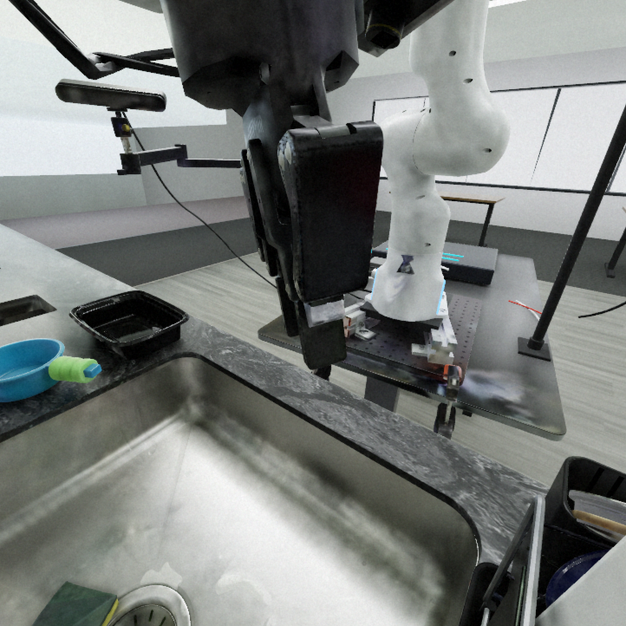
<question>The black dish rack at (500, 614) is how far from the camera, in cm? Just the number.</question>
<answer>16.7</answer>
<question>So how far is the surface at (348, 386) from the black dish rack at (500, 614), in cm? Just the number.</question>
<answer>175.3</answer>
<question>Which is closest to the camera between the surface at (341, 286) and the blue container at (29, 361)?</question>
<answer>surface at (341, 286)</answer>
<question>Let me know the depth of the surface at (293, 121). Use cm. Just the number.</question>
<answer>10.9</answer>
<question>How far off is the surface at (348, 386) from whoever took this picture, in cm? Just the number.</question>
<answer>189.5</answer>
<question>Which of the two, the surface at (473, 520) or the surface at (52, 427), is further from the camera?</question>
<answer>surface at (52, 427)</answer>
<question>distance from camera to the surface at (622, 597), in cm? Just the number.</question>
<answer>11.0</answer>
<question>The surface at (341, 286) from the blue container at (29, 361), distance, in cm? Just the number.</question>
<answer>65.2</answer>
